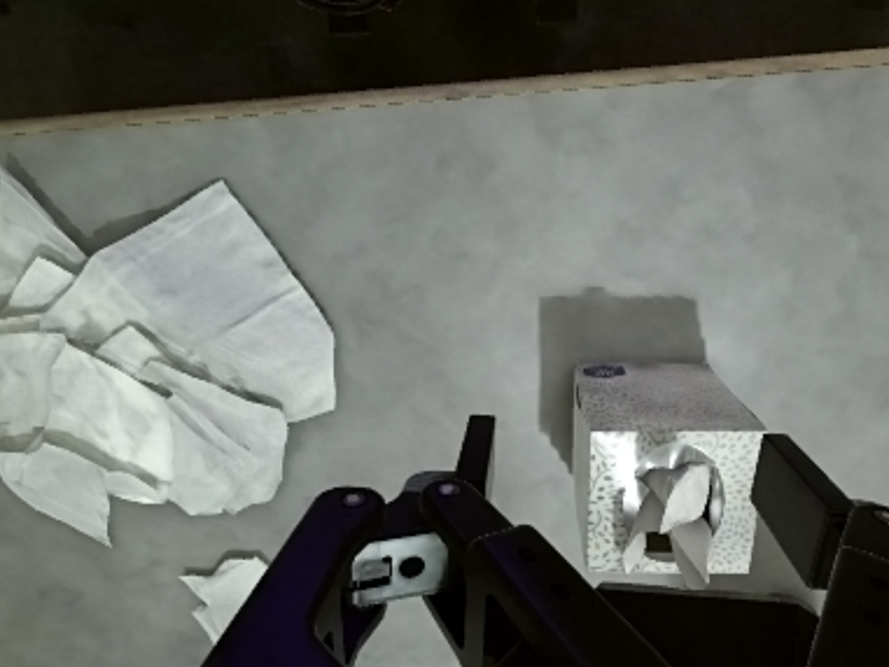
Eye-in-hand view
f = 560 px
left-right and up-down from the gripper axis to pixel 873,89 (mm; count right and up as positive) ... [218, 133]
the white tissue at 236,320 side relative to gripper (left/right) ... left
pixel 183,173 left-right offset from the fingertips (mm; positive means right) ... -308
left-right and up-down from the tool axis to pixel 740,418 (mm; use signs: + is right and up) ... [113, -82]
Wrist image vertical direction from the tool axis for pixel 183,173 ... up
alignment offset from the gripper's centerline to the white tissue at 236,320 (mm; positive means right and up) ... [-269, -40]
